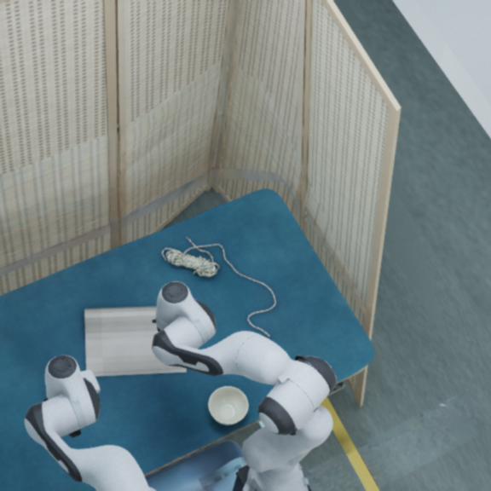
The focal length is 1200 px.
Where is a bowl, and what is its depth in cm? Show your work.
Pixel: (221, 401)
Opposite edges: (214, 391), (241, 419)
Apparent span = sqrt((241 - 214)**2 + (419 - 391)**2) = 39 px
Actual span ~ 11.7 cm
Depth = focal length * actual span / apparent span = 1200 * 11.7 / 39 = 360.0 cm
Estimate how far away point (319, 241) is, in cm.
413.0
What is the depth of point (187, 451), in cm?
353.0
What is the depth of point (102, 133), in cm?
376.5
